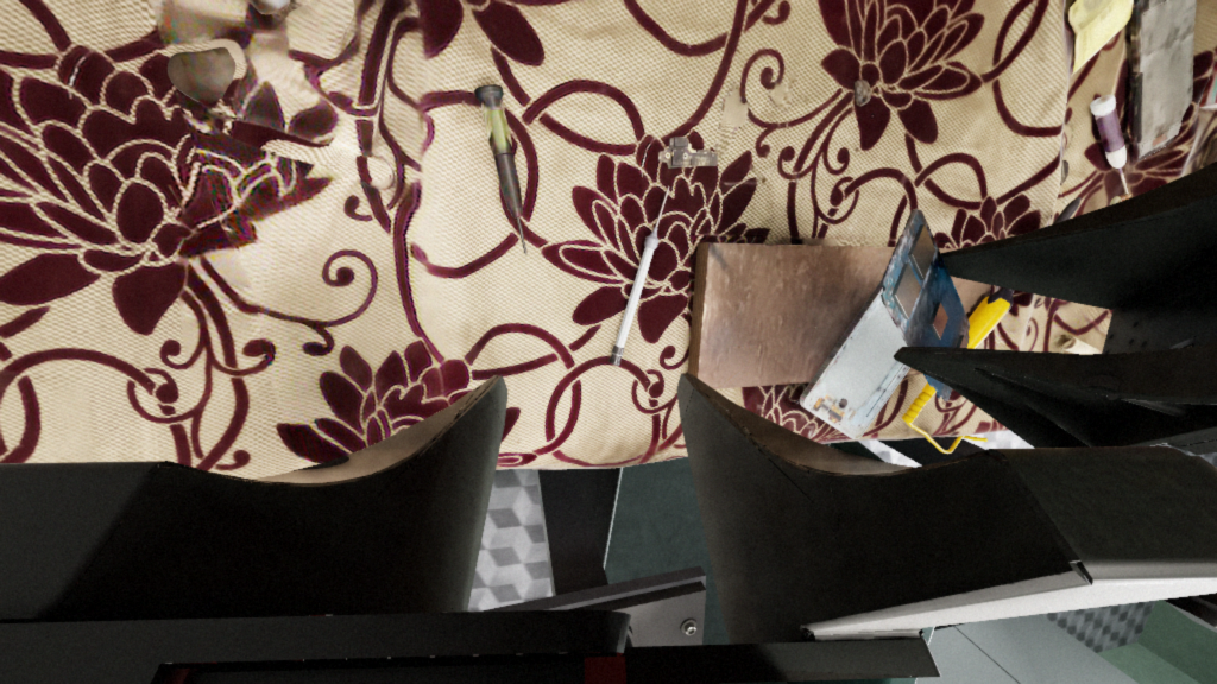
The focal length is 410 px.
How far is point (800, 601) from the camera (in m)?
0.070
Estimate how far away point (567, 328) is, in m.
0.310
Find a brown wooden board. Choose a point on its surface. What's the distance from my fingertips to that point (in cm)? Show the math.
Where the fingertips would meet: pixel (591, 370), depth ≈ 14.5 cm
Brown wooden board: pixel (761, 315), depth ≈ 33.3 cm
Ahead = object depth − fingertip depth = 33.3 − 14.5 = 18.8 cm
Right of the fingertips ≈ 13.0 cm
Down from the fingertips ≈ -3.2 cm
Straight-line distance = √(ahead² + right² + down²) = √(18.8² + 13.0² + (-3.2)²) = 23.1 cm
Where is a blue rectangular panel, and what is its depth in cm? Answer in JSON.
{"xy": [926, 276], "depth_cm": 21.7}
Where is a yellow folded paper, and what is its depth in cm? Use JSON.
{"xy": [1088, 17], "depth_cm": 34.9}
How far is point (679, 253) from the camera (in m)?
0.323
